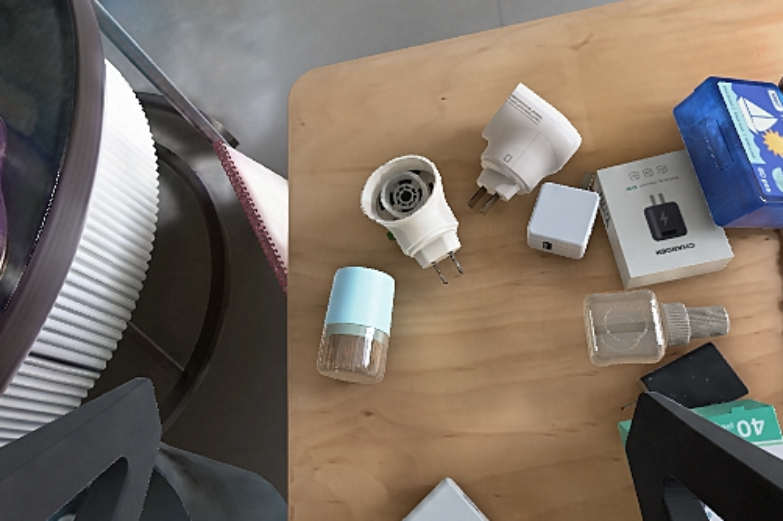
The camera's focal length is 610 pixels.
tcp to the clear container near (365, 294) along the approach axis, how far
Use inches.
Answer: around 9.4 in
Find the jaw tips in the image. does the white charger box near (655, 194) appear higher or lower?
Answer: higher
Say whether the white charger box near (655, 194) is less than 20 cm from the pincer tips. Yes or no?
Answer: no
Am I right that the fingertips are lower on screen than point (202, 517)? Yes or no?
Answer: no
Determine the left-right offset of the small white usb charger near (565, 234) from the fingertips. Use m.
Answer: right: 0.109 m
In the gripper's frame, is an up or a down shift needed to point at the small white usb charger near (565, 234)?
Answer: down
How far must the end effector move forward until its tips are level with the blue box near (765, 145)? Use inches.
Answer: around 10.0 in
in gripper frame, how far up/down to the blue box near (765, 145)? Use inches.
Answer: down: 0.9 in
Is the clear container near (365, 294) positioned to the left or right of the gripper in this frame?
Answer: left
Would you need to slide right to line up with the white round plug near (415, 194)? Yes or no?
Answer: yes
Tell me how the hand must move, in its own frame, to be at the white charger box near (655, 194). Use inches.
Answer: right: 6.3 in, down: 2.2 in, forward: 10.4 in
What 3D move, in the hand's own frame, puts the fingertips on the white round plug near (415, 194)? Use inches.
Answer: right: 0.7 in, down: 2.7 in, forward: 11.4 in
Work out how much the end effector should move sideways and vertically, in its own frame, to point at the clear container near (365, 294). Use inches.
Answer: left: 0.5 in, down: 4.5 in
